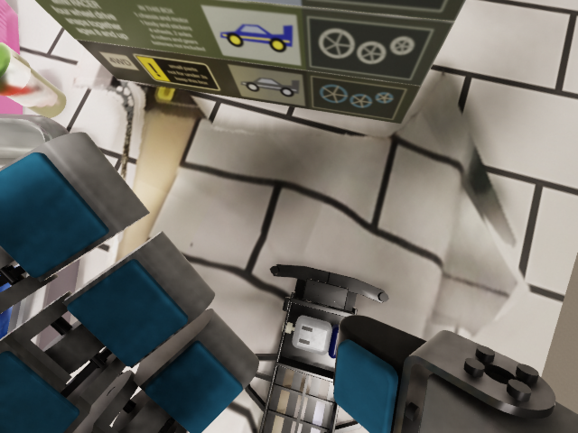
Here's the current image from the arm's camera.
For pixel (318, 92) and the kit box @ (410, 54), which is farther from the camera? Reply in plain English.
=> It's pixel (318, 92).
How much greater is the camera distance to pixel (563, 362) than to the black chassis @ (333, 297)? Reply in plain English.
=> Roughly 60.7 centimetres farther from the camera.
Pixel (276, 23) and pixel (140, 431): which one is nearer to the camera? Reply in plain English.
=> Pixel (140, 431).
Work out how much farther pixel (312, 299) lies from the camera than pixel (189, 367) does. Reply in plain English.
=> Something like 8.8 centimetres.
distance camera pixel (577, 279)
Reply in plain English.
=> That's 81.4 centimetres.
